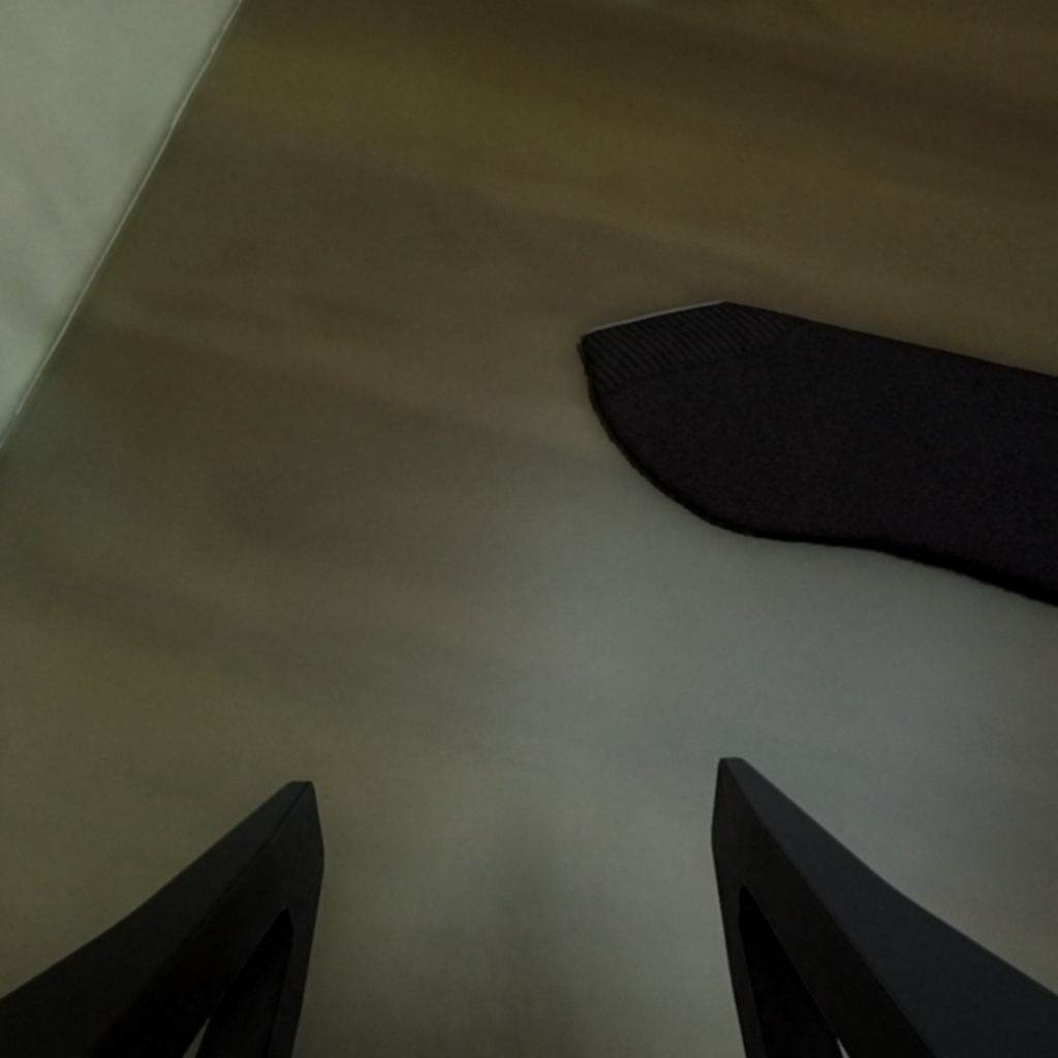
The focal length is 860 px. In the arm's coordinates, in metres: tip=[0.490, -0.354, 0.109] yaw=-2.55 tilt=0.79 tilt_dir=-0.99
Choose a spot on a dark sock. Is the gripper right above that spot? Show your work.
Dark sock: at (896, 429)
Where the gripper would land: (525, 815)
Offset right in the picture ≈ 0.089 m
Offset up in the picture ≈ 0.085 m
Picture right, in the arm's axes = (cos(yaw), sin(yaw)) = (cos(-2.55), sin(-2.55)) = (-0.830, -0.558)
Picture up, in the arm's axes = (-sin(yaw), cos(yaw)) = (0.558, -0.830)
Move = offset right × picture right + offset up × picture up = 0.089 × (-0.830, -0.558) + 0.085 × (0.558, -0.830) = (-0.026, -0.120) m
Target = tip + move = (0.490, -0.354) + (-0.026, -0.120) = (0.464, -0.474) m
Distance to move = √((-0.026)² + (-0.120)²) = 0.123 m
Lined up (within 0.02 m)? 0.123 ≥ 0.02, so no
